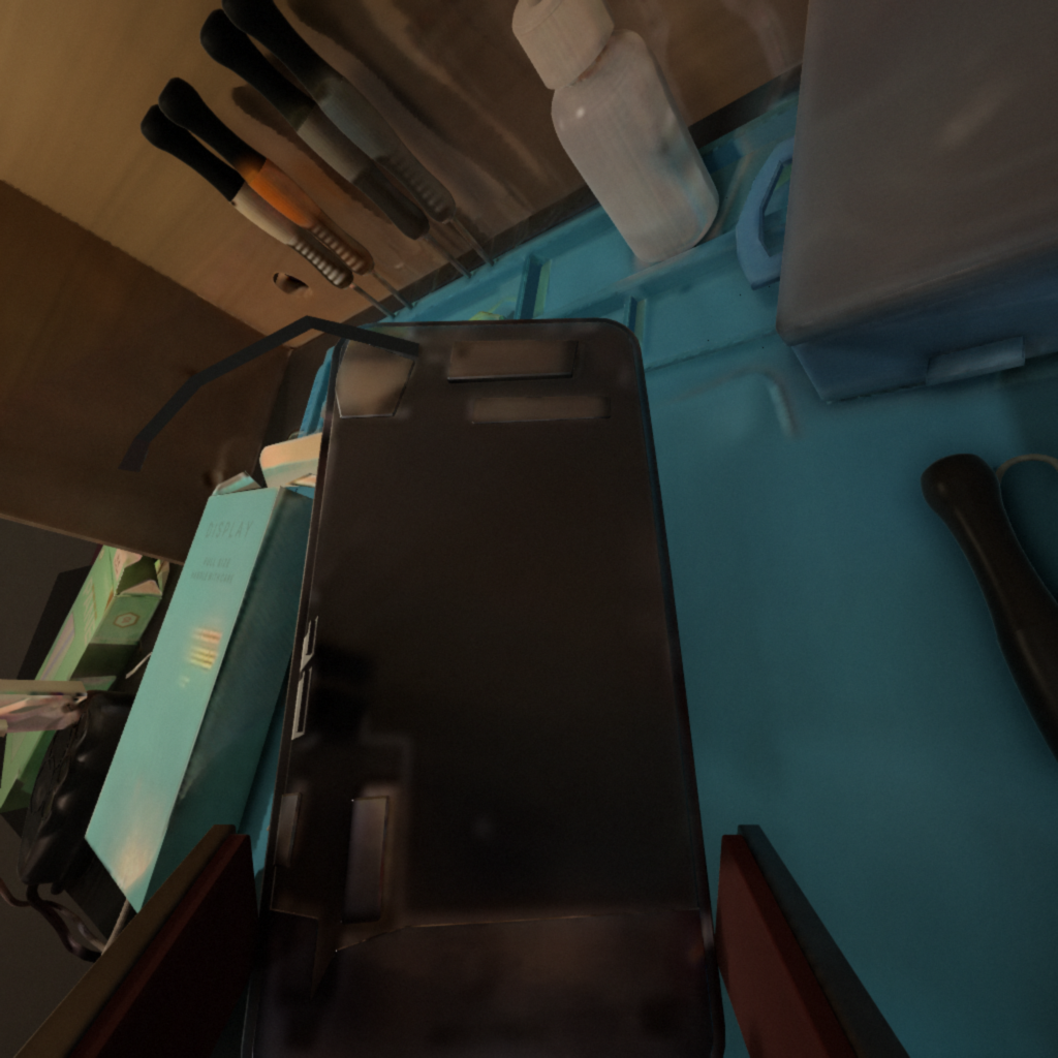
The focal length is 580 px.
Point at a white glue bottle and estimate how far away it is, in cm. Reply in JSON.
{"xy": [607, 101], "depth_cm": 17.3}
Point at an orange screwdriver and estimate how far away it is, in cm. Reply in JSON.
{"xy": [308, 213], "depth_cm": 27.7}
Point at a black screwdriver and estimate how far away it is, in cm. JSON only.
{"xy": [1006, 598], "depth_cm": 11.6}
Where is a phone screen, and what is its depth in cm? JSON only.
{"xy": [547, 813], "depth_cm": 10.3}
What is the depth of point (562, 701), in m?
0.111
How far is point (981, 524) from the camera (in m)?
0.122
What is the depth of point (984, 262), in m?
0.116
